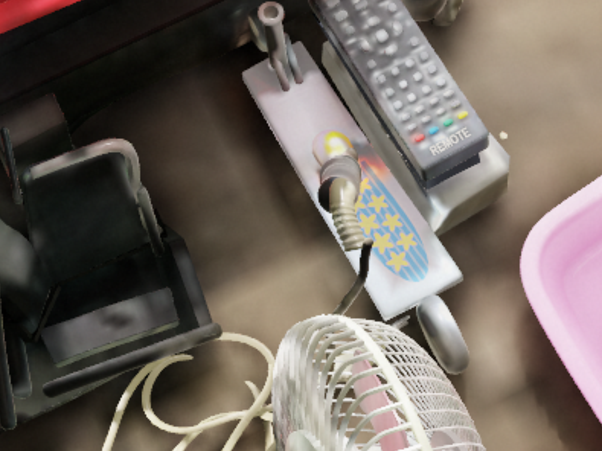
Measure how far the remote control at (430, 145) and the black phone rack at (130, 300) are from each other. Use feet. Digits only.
0.6
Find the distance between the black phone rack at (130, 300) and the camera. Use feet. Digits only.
4.0
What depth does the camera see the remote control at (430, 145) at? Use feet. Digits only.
3.9
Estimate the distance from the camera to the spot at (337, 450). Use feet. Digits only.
3.2
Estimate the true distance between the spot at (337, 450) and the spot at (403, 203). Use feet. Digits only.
0.9
